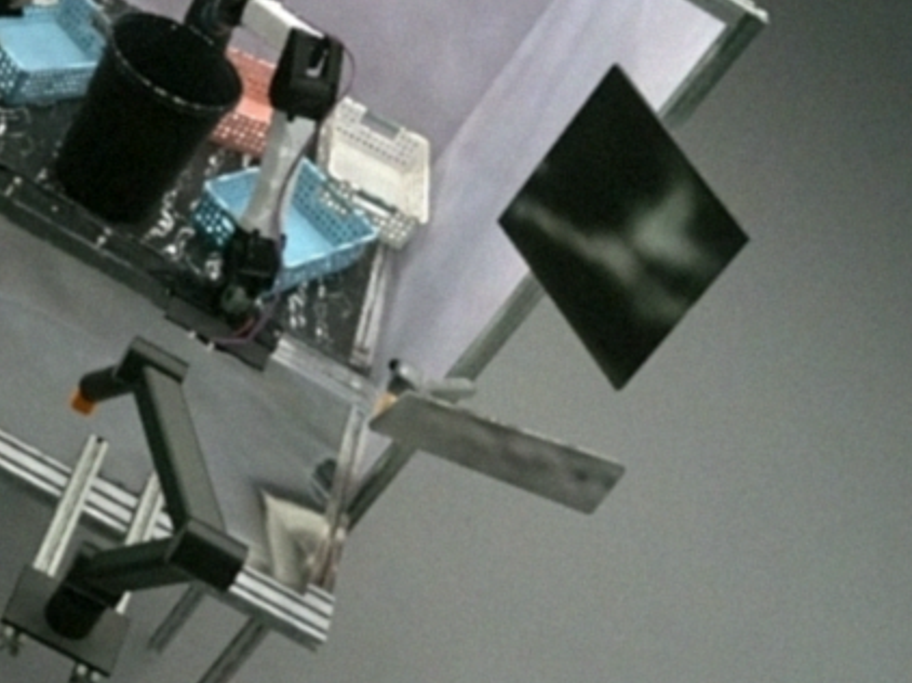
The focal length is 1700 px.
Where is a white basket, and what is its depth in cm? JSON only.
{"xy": [387, 197], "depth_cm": 326.2}
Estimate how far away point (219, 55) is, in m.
2.768
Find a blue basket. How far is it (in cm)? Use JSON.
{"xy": [314, 245], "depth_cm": 301.7}
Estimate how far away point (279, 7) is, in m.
2.734
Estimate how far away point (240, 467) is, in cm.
250.0
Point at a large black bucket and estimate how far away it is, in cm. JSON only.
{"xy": [139, 102], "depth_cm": 261.3}
